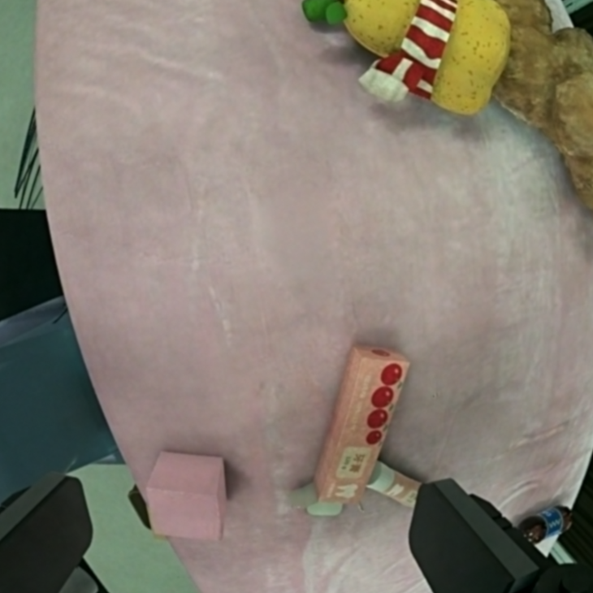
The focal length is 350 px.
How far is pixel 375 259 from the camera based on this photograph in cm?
31.1

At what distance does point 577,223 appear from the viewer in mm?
331

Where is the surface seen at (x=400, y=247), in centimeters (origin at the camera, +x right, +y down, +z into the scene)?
(9.7, -4.5, 31.1)

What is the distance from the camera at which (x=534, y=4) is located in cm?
20.7

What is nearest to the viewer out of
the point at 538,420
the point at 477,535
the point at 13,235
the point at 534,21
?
the point at 477,535

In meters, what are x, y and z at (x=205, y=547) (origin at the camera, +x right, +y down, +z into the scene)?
(-0.111, 0.338, 0.370)

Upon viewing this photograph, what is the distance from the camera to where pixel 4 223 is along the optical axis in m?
0.322

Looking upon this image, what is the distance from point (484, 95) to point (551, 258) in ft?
0.737

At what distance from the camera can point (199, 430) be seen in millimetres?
329

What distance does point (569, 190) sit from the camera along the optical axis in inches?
12.65

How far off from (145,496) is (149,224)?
31.7 cm

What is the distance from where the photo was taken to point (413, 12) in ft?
0.627

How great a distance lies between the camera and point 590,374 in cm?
38.5

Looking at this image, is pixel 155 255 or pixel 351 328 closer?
pixel 155 255

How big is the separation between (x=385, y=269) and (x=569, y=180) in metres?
0.280

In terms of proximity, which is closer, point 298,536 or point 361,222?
point 361,222

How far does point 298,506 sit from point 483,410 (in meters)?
0.240
